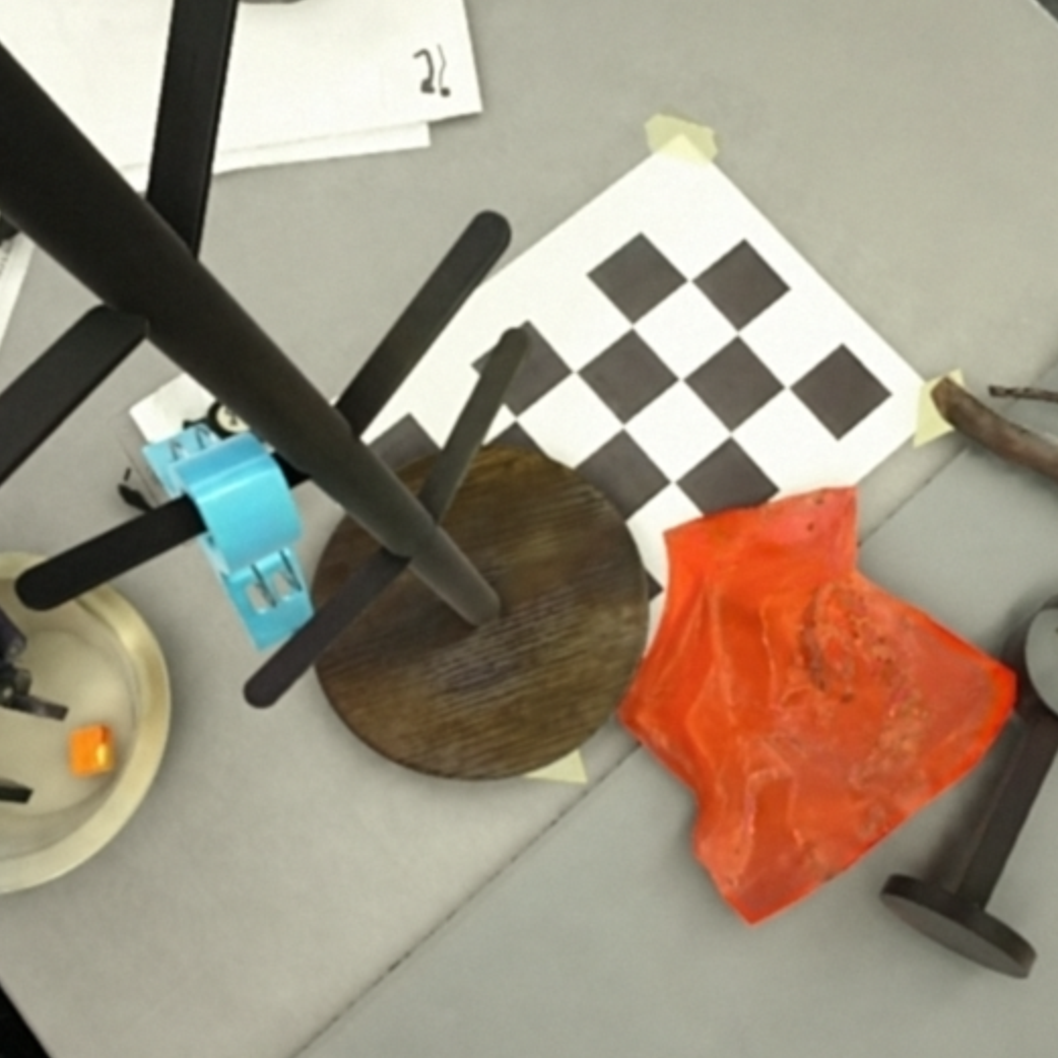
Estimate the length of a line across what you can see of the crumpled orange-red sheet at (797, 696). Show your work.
True size ≈ 18.7 cm
Edge pixels: (663, 530), (900, 824)
Size in pixels = √((900 - 663)² + (824 - 530)²) = 378 px
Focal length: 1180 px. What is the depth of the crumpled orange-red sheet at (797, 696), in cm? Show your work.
Depth = focal length × true size / size in pixels = 1180 × 18.7 / 378 = 58.4 cm
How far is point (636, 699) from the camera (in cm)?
58.1
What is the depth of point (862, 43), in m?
0.684
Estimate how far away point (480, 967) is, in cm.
55.8
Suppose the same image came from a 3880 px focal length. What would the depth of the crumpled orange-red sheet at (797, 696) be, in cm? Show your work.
Depth = focal length × true size / size in pixels = 3880 × 18.7 / 378 = 191.9 cm
